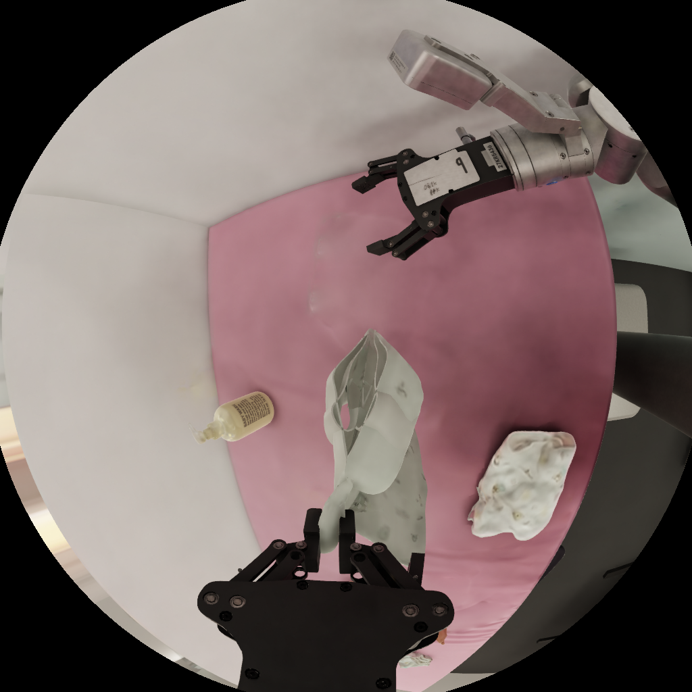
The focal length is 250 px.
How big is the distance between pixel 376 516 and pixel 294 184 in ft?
1.624

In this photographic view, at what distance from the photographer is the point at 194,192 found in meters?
0.349

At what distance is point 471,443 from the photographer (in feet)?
1.059

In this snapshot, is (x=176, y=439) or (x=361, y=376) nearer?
(x=361, y=376)

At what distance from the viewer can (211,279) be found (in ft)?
1.731

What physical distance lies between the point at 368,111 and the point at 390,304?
0.274 m

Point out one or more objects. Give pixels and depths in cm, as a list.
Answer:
- folded printed white cloth [511, 478]: 28.0 cm
- cream pump bottle [246, 408]: 41.0 cm
- pale printed baby garment [380, 476]: 11.8 cm

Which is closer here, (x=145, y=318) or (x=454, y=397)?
(x=454, y=397)

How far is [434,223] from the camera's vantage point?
0.176 m

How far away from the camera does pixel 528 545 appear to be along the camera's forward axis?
27.4cm

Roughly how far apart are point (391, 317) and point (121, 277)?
0.520 meters

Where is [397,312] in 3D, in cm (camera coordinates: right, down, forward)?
(7.4, -4.9, 35.4)

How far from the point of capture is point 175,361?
1.501ft

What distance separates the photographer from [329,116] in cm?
21.7

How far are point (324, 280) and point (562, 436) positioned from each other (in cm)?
44.6

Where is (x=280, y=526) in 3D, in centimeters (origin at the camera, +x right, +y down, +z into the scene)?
(-17.6, 48.7, 53.2)

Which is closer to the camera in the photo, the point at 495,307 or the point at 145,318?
the point at 495,307

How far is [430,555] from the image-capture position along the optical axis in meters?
0.362
